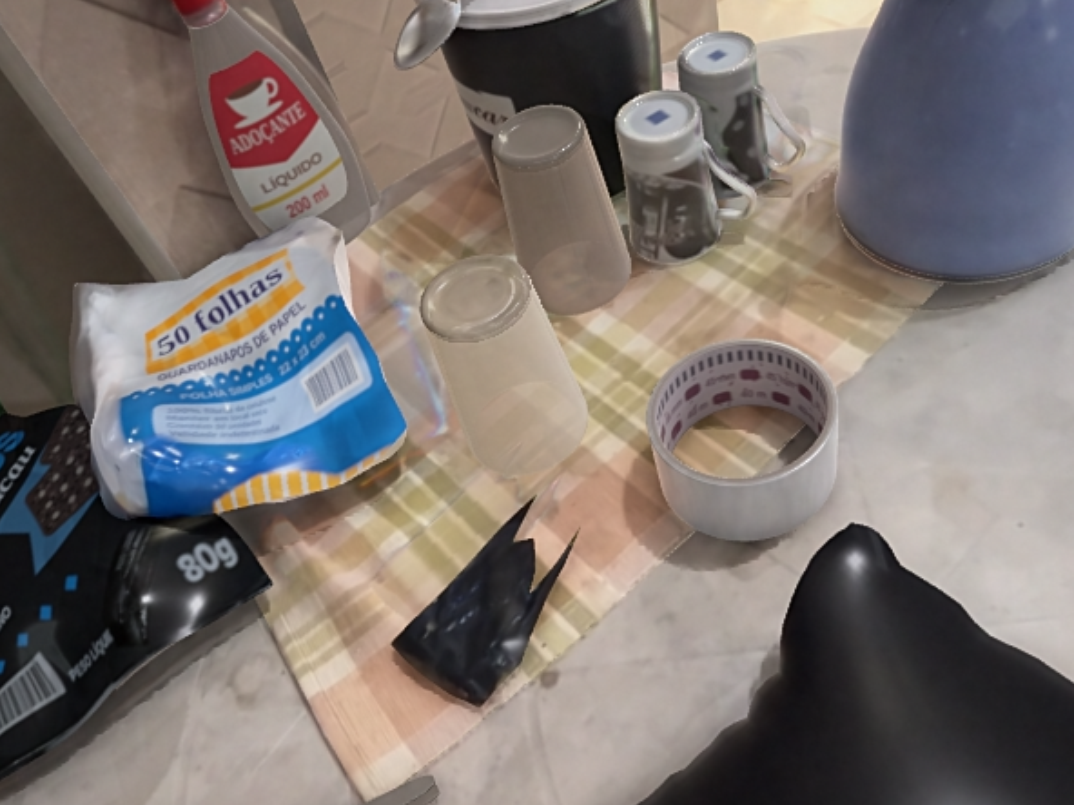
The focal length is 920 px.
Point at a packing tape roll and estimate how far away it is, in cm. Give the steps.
Position in the image: (708, 390)
Edges: (742, 339), (742, 539)
Size in pixels = 539 − 339 = 200 px
Real size ≈ 9.8 cm
Distance from the camera = focal length × real size ÷ size in pixels = 920 × 9.8 ÷ 200 = 45.1 cm
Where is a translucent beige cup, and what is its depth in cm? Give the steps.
Position in the image: (528, 381)
Edges: (461, 259), (545, 469)
Size in pixels = √((545 − 461)² + (469 − 259)²) = 226 px
Real size ≈ 11.4 cm
Distance from the camera = focal length × real size ÷ size in pixels = 920 × 11.4 ÷ 226 = 46.4 cm
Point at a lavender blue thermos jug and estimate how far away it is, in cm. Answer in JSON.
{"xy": [1031, 84], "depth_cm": 41.9}
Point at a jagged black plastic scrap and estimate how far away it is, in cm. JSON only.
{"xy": [476, 633], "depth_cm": 43.2}
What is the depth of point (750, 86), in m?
0.533
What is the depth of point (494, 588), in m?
0.448
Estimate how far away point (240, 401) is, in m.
0.513
